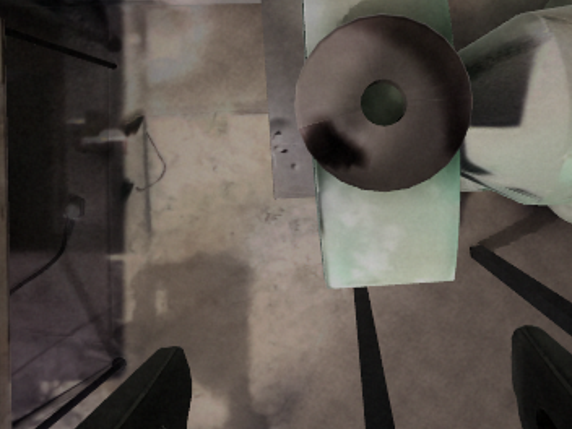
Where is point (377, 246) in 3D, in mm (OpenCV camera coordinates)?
(33, 10, 146)

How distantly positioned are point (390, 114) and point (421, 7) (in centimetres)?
3.7

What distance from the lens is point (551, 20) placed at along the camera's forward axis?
0.190m

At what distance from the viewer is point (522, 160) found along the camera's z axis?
200 millimetres

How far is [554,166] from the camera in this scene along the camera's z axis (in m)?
0.193

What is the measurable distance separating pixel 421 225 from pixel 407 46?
0.059 meters

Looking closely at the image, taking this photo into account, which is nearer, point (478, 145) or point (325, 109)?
point (325, 109)

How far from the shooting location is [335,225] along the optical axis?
0.144 meters

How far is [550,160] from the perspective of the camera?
19.2cm

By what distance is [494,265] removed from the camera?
50.44 inches

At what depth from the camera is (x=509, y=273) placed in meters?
1.167

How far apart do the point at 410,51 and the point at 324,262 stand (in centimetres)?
7.7

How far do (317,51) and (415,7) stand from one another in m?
0.037

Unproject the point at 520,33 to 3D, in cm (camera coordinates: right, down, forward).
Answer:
(12.2, -9.4, 19.6)

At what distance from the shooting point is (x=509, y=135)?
0.646 ft
